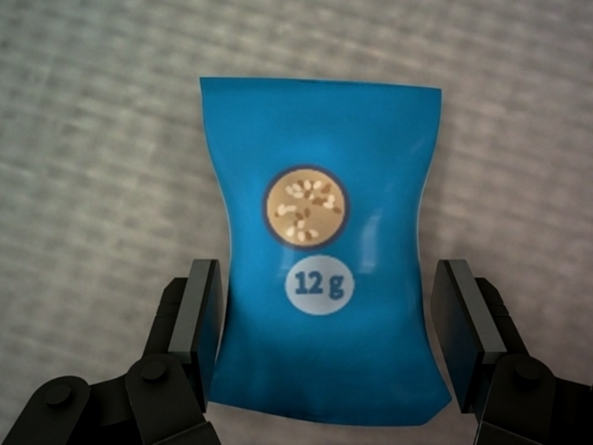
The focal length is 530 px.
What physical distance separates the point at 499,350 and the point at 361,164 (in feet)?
0.19

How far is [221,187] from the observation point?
0.493 feet

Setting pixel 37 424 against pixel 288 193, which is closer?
pixel 37 424

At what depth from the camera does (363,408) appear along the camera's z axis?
15.1 centimetres

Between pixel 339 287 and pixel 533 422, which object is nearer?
pixel 533 422

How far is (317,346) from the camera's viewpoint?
0.15 m

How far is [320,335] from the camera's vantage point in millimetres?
146

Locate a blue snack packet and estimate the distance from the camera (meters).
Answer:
(347,233), 0.140 meters

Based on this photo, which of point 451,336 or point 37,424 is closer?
point 37,424

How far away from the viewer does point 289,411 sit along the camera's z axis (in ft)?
0.50

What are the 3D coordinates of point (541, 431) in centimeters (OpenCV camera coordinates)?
(4.7, 4.0, 10.2)

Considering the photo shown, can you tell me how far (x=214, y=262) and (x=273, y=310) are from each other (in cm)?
2.1

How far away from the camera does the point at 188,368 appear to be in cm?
12.1

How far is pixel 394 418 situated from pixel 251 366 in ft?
0.14

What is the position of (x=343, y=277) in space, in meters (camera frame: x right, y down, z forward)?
(0.012, 0.014, 0.140)

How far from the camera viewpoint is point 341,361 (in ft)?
0.49

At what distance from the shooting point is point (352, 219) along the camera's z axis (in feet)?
0.46
